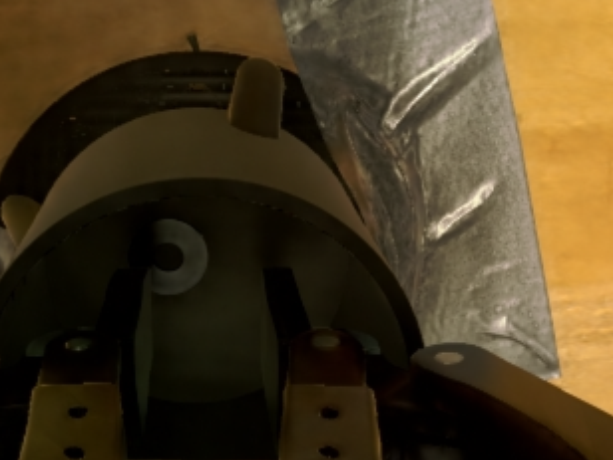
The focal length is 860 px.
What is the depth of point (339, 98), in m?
0.202
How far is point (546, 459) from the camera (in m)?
0.110
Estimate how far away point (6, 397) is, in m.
0.133
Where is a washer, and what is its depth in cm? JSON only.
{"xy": [188, 239], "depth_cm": 20.6}
